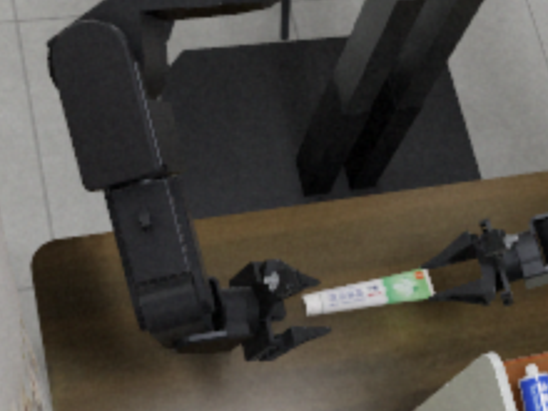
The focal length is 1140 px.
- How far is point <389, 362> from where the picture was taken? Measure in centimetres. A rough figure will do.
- That's 158 cm.
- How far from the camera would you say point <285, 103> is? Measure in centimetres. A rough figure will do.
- It's about 228 cm away.
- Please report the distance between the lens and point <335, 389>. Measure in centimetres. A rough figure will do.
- 155 cm or so.
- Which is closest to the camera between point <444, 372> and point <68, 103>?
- Pretty sure it's point <68, 103>.
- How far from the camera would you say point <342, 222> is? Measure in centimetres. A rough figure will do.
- Close to 165 cm.
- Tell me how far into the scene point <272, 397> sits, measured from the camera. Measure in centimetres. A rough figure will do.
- Close to 153 cm.
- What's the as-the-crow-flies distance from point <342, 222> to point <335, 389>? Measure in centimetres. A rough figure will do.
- ~25 cm
